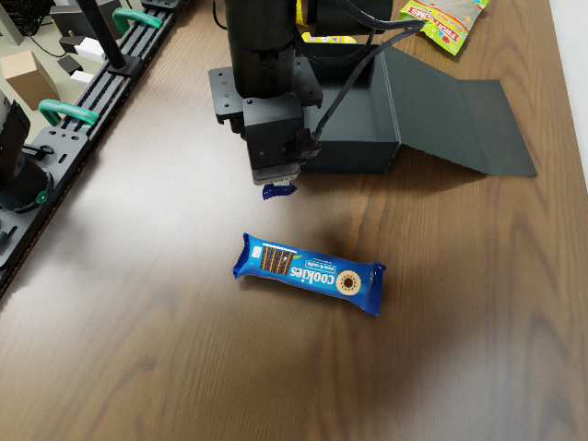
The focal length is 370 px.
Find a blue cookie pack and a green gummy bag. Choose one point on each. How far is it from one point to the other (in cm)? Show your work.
Blue cookie pack: at (295, 260), depth ≈ 44.1 cm
Green gummy bag: at (441, 12), depth ≈ 71.8 cm
Gap across the image ≈ 50.2 cm
Depth gap = 71.8 − 44.1 = 27.7 cm
Straight-line distance = √(gap across the image² + depth gap²) = √(50.2² + 27.7²) = 57.3 cm
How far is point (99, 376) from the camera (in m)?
0.41
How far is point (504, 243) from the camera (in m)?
0.51
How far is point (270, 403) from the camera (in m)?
0.40
